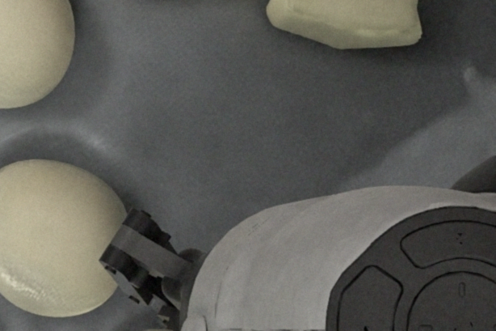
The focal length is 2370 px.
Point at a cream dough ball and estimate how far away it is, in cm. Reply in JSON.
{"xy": [17, 214], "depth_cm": 96.8}
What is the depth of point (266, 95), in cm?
102.8
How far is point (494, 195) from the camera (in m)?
0.73
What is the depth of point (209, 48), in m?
1.03
